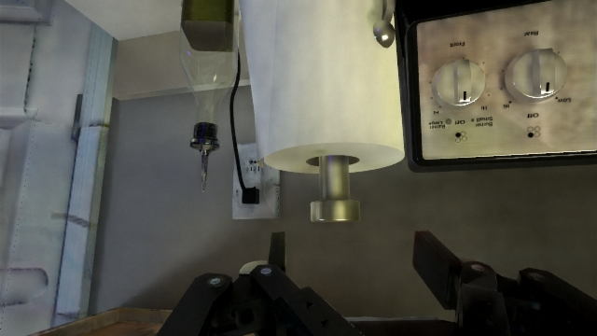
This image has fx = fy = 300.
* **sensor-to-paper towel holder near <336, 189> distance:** 0.210 meters
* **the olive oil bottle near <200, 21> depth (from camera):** 0.319 meters
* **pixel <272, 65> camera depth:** 0.211 meters
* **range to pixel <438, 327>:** 0.090 meters
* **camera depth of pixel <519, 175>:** 0.400 meters
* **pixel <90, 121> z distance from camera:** 0.557 meters
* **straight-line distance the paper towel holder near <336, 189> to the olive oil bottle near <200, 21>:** 0.240 meters
